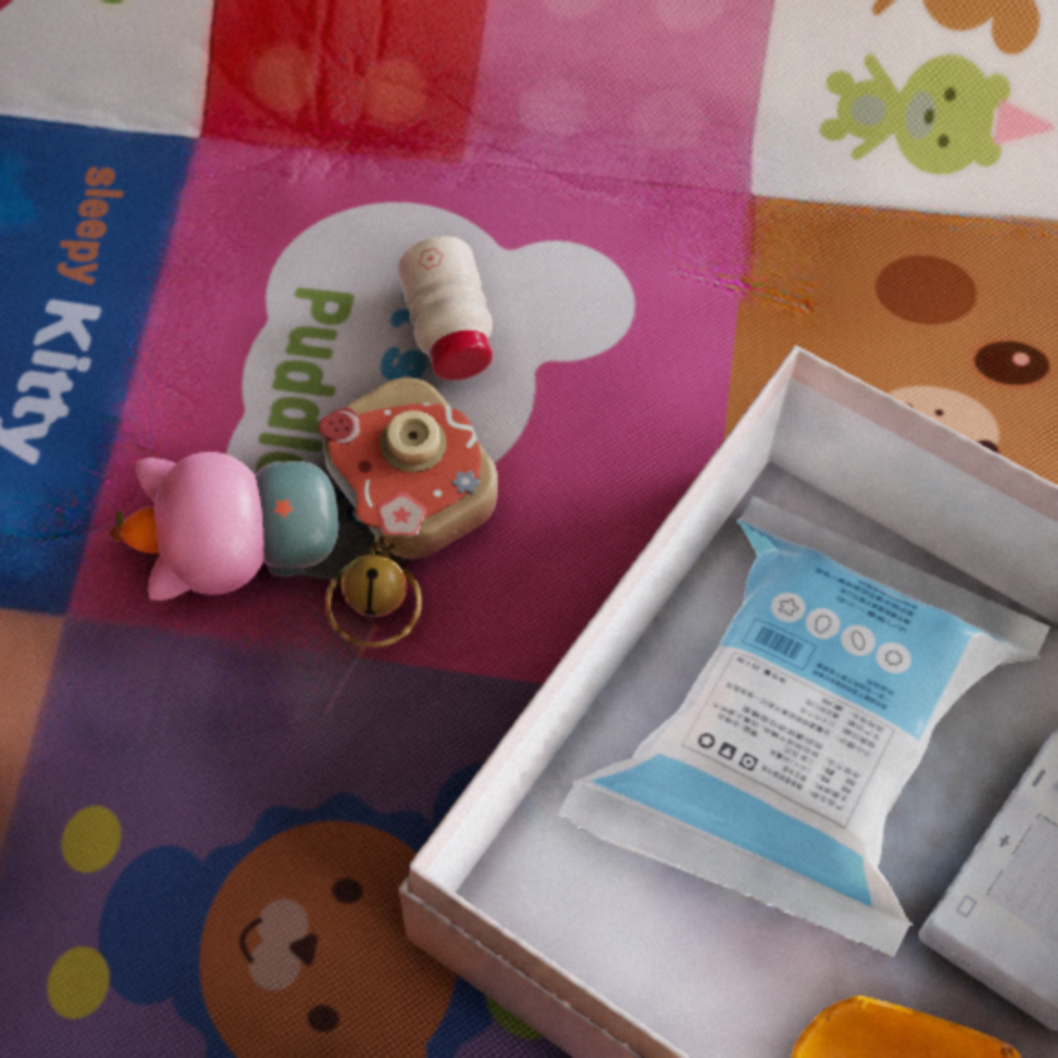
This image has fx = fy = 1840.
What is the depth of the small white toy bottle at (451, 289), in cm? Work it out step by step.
Physical span ≈ 2.6 cm
Opposite edges: (406, 303), (481, 281)
Apparent span = sqrt((481 - 406)^2 + (303 - 281)^2) = 78 px
Distance = focal length * physical span / apparent span = 1840 * 2.6 / 78 = 61.3 cm
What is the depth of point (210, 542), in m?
0.567
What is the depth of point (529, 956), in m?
0.467
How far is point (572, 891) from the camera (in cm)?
53.9
